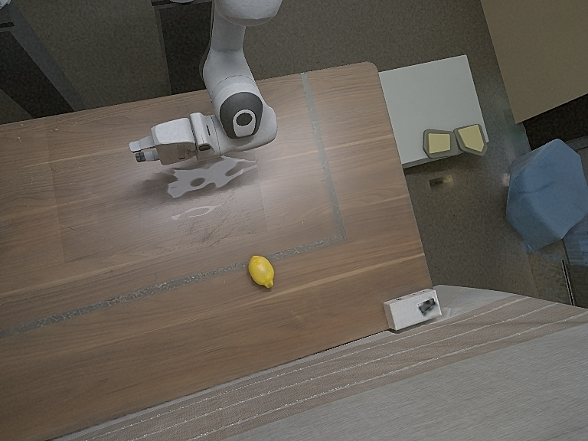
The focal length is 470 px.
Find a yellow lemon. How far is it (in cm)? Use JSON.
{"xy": [263, 277], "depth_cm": 114.6}
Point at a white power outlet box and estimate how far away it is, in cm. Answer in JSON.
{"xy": [428, 307], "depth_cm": 123.7}
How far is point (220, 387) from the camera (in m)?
1.135
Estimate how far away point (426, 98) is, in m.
2.033
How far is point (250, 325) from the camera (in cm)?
118.5
